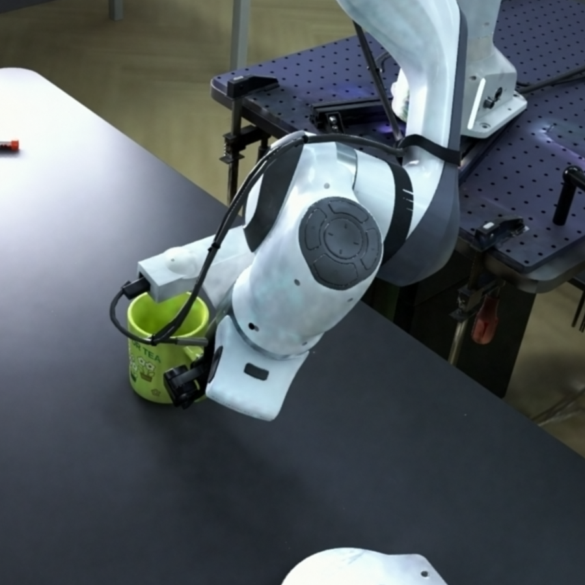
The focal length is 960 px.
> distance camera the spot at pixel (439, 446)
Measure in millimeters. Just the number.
1038
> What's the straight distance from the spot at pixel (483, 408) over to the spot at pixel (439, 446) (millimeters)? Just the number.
85
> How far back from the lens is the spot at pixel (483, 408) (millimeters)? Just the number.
1090
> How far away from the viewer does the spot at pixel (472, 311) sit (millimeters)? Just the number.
1325
